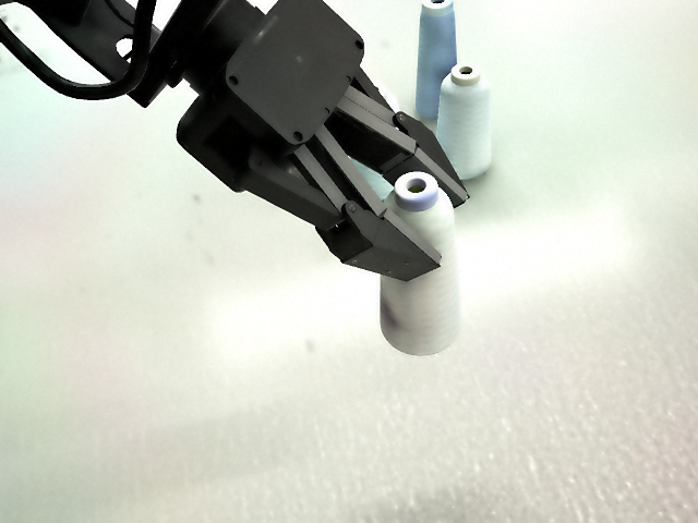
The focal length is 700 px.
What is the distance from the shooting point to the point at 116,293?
23.16 inches

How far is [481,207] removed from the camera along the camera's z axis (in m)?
0.61

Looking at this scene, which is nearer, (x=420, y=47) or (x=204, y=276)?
(x=204, y=276)

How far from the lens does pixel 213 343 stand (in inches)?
21.50

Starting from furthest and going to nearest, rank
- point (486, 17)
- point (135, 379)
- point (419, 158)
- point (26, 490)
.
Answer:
point (486, 17), point (135, 379), point (26, 490), point (419, 158)

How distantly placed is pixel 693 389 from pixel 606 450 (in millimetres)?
80

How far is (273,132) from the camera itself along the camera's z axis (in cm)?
28.8

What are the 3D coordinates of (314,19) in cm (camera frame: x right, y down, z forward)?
(-1.6, -11.0, 31.9)

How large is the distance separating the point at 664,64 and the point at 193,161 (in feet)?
1.59

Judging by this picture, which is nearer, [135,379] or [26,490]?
[26,490]

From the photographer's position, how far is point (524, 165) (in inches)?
25.25

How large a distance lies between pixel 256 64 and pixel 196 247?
34.3 centimetres

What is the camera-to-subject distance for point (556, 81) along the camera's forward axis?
715 millimetres

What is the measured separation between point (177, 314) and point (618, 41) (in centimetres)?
53.9

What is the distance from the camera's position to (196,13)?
0.921 feet

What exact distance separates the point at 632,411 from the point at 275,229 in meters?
0.32

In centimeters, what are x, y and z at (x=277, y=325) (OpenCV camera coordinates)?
(-5.6, 5.0, 55.2)

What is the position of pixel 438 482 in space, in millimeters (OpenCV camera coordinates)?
(59, 144, 458)

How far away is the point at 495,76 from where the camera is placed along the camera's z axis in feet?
2.39

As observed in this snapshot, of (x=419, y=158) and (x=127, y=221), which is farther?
(x=127, y=221)

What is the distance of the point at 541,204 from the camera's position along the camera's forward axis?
60.8cm

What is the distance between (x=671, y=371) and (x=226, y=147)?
0.36 metres

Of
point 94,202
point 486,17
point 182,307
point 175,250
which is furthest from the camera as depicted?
point 486,17
